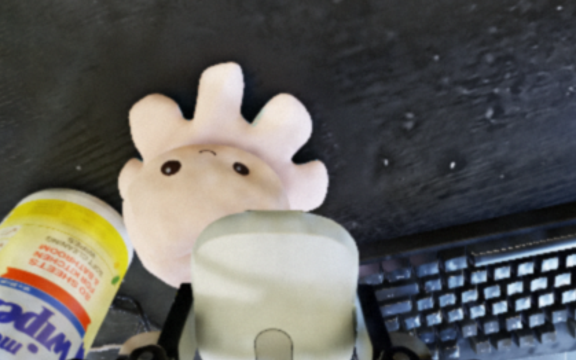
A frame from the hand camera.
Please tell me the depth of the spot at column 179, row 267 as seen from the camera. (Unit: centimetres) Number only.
25.7

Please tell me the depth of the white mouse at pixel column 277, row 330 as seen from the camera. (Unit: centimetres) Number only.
14.8

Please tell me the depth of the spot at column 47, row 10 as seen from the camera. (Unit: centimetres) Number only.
28.6

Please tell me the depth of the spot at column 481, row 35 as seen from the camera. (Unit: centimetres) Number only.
29.2

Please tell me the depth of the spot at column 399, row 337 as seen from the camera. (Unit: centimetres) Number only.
14.4

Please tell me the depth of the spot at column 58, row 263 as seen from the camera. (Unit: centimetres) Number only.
30.0

